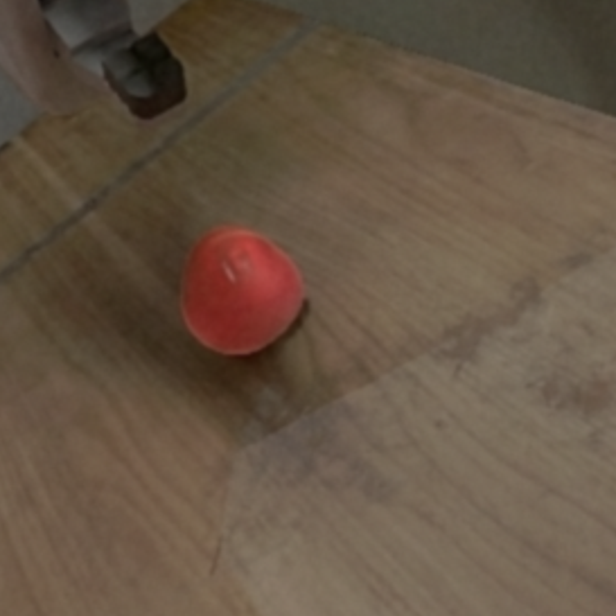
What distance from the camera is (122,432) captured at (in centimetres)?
52.8

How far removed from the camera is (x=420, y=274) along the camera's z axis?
1.618 feet

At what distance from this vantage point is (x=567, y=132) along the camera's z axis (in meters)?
0.515

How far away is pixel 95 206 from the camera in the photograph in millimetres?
747

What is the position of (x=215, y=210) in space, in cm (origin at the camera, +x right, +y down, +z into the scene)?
(-5.5, -5.7, 65.0)

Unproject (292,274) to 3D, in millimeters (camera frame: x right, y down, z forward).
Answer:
(-7, -15, 502)

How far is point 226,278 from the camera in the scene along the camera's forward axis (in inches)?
19.04

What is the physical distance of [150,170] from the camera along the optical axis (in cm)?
74.4

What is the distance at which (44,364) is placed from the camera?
62.2 centimetres

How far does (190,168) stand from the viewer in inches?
28.05

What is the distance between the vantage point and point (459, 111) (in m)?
0.584
